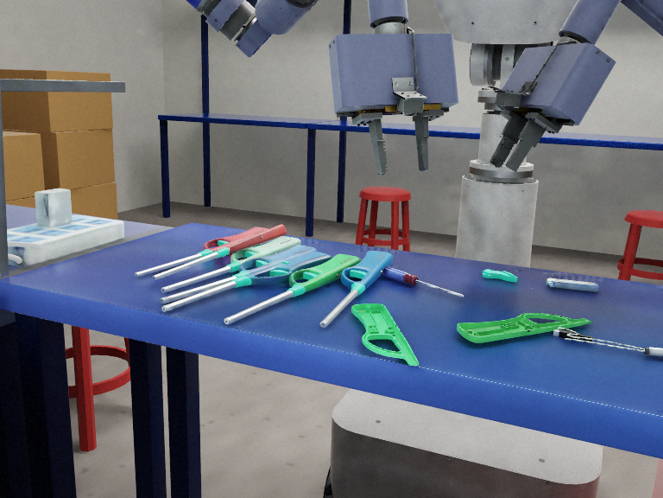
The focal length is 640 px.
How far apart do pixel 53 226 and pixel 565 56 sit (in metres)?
0.795

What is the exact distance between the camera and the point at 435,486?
4.134 ft

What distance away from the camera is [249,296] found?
75.1cm

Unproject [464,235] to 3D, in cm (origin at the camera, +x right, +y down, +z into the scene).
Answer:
(29.1, -2.9, 140.0)

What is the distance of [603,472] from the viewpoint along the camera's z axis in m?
1.759

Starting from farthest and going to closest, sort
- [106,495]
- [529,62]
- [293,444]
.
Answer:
[293,444] > [106,495] > [529,62]

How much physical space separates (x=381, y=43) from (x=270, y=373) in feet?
5.612

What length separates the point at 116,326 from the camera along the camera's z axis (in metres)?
0.714

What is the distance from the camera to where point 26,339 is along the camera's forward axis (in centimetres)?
79.8

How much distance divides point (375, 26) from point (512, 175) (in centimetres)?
64.5

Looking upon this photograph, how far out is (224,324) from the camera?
2.173 feet

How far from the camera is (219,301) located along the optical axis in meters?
0.733

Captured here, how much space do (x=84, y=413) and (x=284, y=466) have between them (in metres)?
0.568

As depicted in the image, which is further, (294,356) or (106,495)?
(106,495)

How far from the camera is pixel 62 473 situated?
33.59 inches

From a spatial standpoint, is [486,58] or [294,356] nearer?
[294,356]

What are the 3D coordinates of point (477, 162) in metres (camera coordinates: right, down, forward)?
(0.317, -0.188, 1.389)
